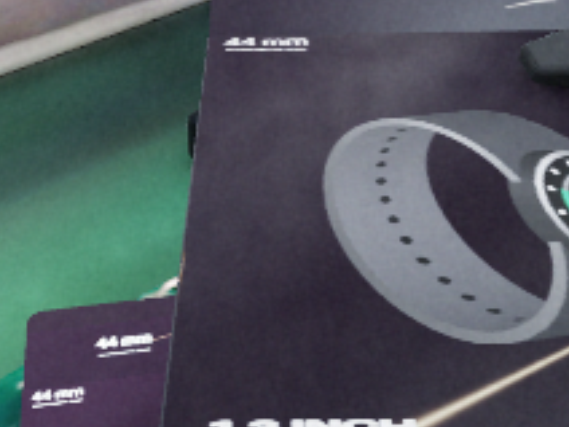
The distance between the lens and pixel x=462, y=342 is 11.7 cm.
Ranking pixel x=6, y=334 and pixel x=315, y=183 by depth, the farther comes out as pixel x=6, y=334.
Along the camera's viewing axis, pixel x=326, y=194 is 15.1 cm out.
